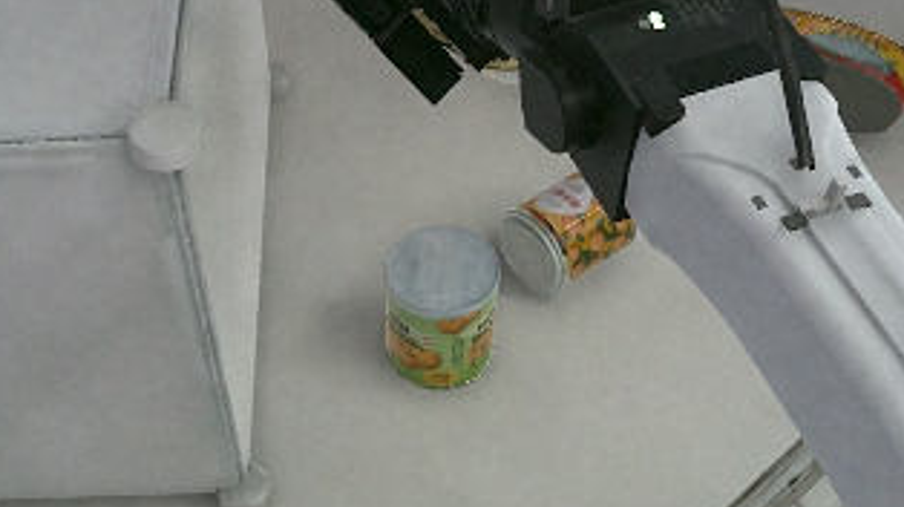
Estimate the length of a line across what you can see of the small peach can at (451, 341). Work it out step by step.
Real size ≈ 7.1 cm
Edges: (386, 341), (491, 341)
Size in pixels = 491 − 386 = 105 px
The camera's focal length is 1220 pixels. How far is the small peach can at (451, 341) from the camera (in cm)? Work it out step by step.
Depth = focal length × real size / size in pixels = 1220 × 7.1 / 105 = 82.5 cm
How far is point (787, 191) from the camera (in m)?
0.372
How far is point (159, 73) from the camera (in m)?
0.577
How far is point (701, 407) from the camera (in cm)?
82.4
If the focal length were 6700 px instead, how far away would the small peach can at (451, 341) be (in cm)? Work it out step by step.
Depth = focal length × real size / size in pixels = 6700 × 7.1 / 105 = 453.0 cm
